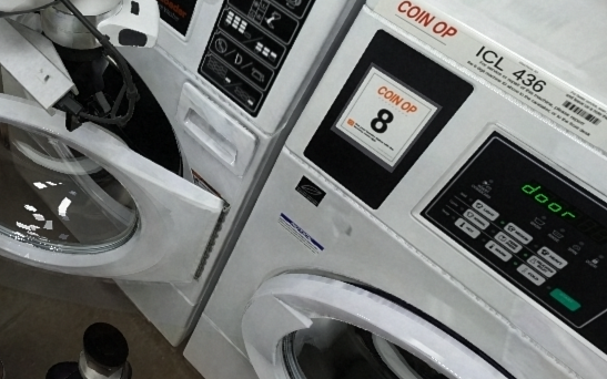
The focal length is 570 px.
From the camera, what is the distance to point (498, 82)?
0.592m

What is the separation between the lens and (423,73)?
2.033 feet

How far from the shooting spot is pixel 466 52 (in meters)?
0.590

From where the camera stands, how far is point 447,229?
0.696 m

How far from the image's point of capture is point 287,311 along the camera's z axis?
2.900ft

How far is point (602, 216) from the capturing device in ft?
2.010

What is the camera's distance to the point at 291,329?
0.902 metres
